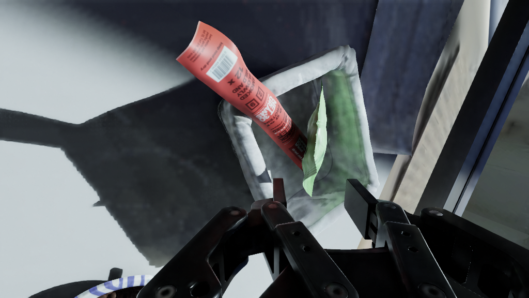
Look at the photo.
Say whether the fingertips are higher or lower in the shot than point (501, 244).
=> higher
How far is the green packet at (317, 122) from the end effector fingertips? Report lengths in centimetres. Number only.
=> 8.8
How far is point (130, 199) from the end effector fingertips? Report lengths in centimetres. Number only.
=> 19.7
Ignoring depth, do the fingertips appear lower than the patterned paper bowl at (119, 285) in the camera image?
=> no
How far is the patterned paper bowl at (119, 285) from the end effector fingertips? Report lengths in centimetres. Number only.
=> 21.4
